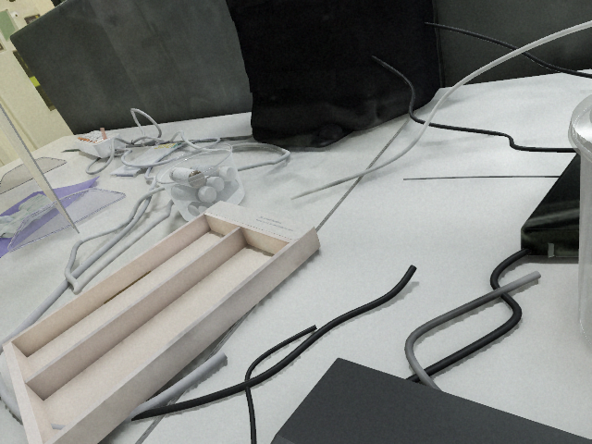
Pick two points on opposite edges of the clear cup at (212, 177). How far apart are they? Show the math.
True size ~ 10.0 cm
Edges: (168, 193), (237, 169)
Size in the image = sqrt((237 - 168)**2 + (193 - 169)**2) = 73 px
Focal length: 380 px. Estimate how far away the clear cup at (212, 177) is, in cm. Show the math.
Depth = focal length * true size / size in the image = 380 * 10.0 / 73 = 52.1 cm
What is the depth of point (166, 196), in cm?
67.3
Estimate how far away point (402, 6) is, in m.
0.559
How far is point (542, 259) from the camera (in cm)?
30.2
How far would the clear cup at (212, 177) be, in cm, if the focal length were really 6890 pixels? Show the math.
Depth = focal length * true size / size in the image = 6890 * 10.0 / 73 = 943.8 cm
